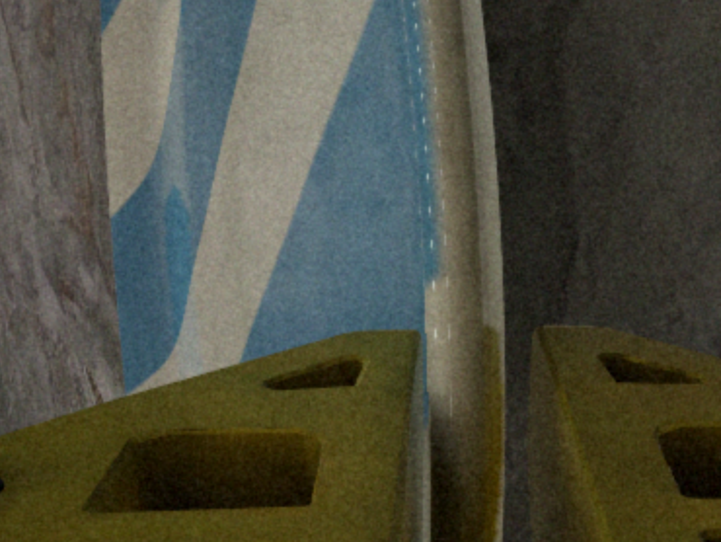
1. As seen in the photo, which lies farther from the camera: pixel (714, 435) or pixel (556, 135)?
Pixel (556, 135) is further.
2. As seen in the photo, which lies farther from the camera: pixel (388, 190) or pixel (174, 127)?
Pixel (174, 127) is further.
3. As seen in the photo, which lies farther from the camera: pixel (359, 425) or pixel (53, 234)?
Pixel (53, 234) is further.
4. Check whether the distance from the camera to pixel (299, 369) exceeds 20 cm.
no
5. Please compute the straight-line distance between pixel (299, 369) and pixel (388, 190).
They're about 3.2 cm apart.
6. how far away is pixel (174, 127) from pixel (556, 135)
~9.3 cm
